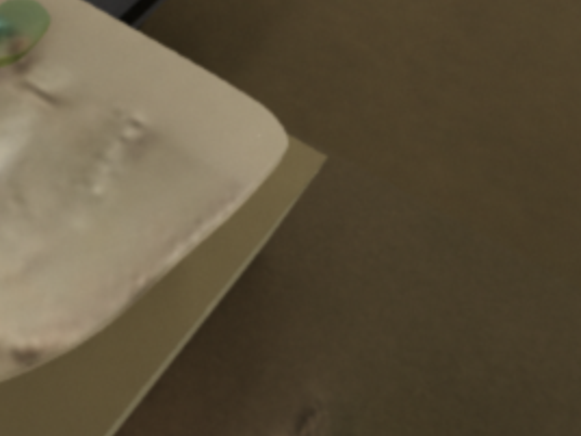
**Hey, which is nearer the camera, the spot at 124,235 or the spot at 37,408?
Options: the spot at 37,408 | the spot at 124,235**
the spot at 124,235

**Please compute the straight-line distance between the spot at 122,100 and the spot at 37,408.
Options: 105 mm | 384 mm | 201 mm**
201 mm

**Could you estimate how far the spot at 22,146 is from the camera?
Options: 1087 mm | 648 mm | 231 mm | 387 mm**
231 mm

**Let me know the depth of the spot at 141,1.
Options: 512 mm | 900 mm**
512 mm

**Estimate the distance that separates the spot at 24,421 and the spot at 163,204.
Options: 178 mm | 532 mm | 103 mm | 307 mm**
178 mm

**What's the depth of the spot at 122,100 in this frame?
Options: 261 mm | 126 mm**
261 mm

